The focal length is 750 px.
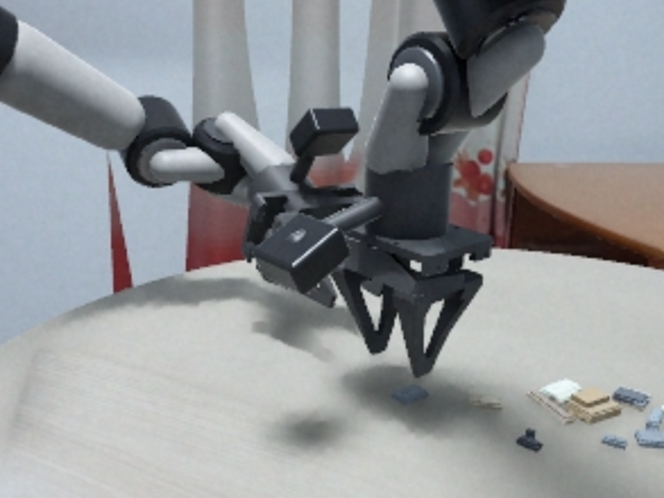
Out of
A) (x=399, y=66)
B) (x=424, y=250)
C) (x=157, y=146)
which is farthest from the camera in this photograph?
(x=157, y=146)

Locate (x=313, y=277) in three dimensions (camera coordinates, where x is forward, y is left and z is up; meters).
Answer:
(0.429, 0.010, -0.016)

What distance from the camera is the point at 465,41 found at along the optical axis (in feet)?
1.29

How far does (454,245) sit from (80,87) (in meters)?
0.32

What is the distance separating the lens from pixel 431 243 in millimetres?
467

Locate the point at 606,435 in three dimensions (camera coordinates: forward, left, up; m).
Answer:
(0.488, -0.186, -0.126)

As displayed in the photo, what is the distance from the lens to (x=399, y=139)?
0.44m

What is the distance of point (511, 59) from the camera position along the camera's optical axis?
39.4 centimetres

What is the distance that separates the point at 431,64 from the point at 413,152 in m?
0.06

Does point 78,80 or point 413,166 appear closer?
point 413,166

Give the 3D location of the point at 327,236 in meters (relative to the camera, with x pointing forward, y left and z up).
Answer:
(0.430, 0.002, 0.007)

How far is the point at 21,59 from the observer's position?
559 millimetres

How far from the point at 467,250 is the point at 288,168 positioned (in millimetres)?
238

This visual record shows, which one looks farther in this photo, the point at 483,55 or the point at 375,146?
the point at 375,146

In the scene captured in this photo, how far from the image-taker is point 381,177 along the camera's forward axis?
46.7 cm

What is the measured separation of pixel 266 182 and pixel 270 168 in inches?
0.56

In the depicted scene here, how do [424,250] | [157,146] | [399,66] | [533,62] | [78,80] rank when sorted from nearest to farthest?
[533,62], [399,66], [424,250], [78,80], [157,146]

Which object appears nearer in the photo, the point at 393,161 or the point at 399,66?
the point at 399,66

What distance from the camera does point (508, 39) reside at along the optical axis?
0.39m

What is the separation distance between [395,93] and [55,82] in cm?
29.1

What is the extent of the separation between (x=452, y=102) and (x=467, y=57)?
0.03 m

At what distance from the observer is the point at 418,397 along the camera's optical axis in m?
0.54

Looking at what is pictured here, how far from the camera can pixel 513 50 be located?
39.1 centimetres
